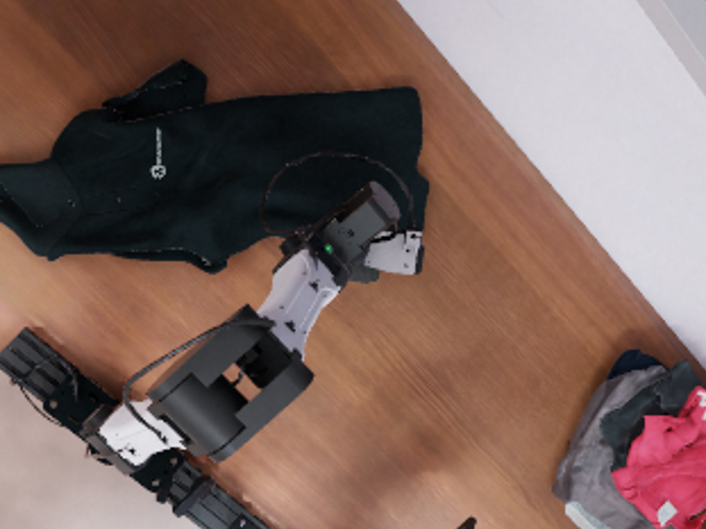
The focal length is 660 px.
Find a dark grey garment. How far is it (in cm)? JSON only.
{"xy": [614, 421], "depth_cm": 111.8}
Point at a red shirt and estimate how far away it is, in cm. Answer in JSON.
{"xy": [704, 434], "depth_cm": 111.5}
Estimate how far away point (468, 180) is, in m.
1.077
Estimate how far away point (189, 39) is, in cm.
94.1
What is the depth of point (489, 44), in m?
0.946
